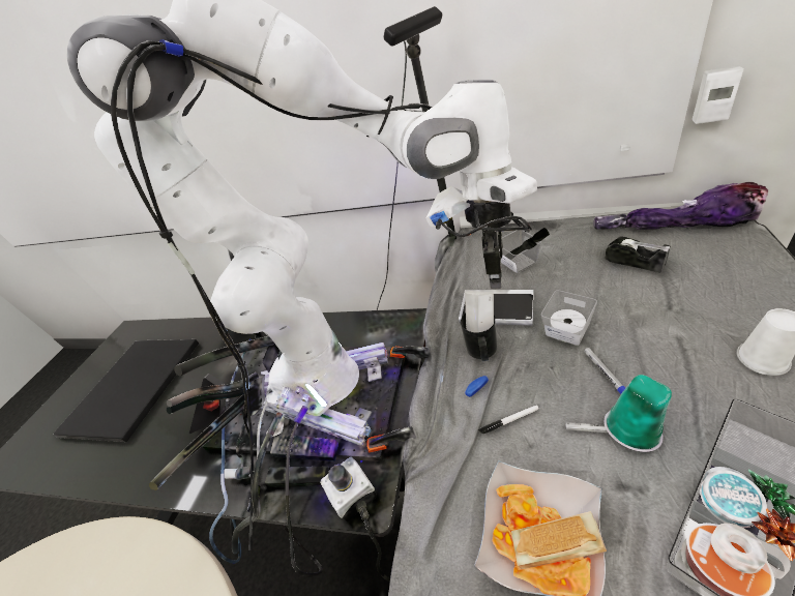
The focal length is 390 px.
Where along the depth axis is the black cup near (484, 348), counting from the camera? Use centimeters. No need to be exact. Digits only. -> 88
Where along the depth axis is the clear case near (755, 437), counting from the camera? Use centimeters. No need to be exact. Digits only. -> 70
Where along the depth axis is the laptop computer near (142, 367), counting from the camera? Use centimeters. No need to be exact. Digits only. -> 119
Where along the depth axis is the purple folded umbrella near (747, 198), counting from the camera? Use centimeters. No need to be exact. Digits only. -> 108
